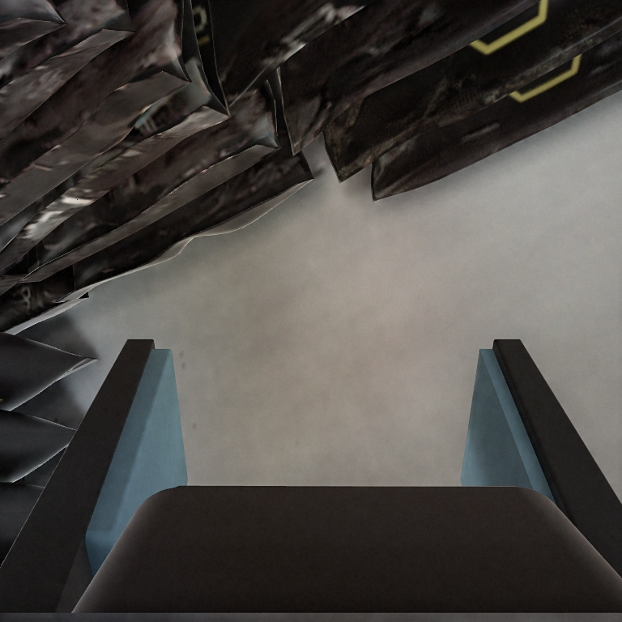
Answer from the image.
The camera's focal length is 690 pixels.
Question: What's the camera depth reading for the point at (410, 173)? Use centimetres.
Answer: 21.1 centimeters

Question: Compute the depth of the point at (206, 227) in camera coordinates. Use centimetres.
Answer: 24.7 centimeters

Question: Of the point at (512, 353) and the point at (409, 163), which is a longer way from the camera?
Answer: The point at (409, 163)

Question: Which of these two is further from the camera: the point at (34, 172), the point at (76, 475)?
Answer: The point at (34, 172)

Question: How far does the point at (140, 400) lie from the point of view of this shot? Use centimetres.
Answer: 9.6 centimeters

